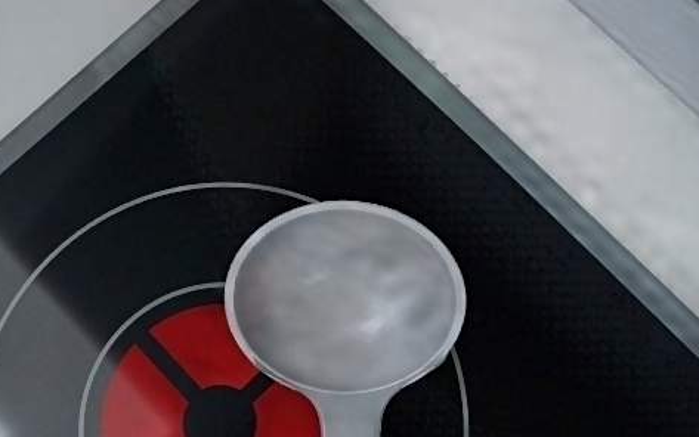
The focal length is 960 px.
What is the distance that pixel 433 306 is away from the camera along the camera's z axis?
6.29 inches

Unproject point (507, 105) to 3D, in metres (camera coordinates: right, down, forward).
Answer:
(0.037, -0.027, 0.227)

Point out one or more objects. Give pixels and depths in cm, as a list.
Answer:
- spoon [346,297]: 16.5 cm

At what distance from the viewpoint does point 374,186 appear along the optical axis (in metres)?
0.22

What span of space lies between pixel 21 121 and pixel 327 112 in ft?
0.24

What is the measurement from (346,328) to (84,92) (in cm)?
9.7

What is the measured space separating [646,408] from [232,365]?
9.0cm

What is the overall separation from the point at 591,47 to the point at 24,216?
0.14m

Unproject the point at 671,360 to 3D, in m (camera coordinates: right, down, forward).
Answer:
(0.070, 0.031, 0.210)

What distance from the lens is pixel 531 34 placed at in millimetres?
231

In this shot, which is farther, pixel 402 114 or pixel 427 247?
pixel 402 114

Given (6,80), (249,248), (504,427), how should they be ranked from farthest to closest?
(6,80) > (504,427) > (249,248)

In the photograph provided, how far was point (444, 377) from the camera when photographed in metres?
0.21

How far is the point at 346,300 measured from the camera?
16.6 centimetres

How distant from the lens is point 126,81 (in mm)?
223

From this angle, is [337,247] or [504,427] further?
[504,427]

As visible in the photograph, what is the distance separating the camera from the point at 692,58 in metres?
0.21

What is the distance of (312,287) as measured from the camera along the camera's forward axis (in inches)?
6.50
